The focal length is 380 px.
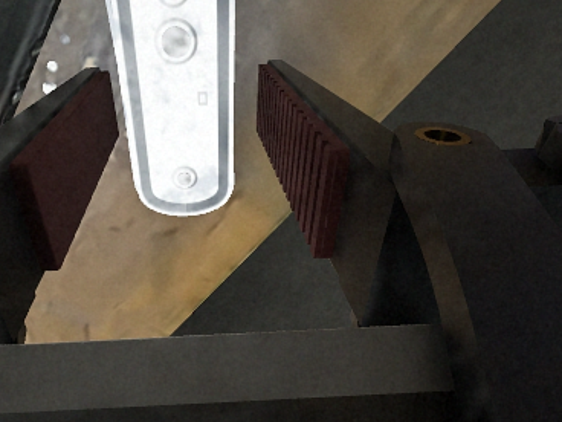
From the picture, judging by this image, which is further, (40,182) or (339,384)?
(40,182)

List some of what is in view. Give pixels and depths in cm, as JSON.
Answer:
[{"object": "white plate", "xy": [161, 112], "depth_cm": 12.6}]

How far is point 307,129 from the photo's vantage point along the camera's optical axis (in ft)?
0.233

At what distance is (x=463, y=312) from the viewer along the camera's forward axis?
2.6 cm

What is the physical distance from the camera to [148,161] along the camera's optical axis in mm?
134

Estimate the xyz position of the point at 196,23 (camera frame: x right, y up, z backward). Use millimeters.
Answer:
(-27, 59, -114)

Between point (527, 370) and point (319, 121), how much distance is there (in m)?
0.056

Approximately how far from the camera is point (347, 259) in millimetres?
64

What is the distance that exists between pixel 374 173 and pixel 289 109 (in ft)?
0.117

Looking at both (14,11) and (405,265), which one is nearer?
(405,265)

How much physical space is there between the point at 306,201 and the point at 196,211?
0.085 m

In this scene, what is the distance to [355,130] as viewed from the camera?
6.6cm

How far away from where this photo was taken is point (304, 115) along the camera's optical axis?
0.074 m

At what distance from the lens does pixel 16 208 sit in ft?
0.168

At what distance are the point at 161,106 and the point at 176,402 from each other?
11.9 cm

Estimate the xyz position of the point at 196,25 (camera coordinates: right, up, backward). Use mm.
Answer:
(-27, 59, -114)

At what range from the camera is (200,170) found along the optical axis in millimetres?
141

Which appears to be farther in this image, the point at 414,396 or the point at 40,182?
the point at 40,182
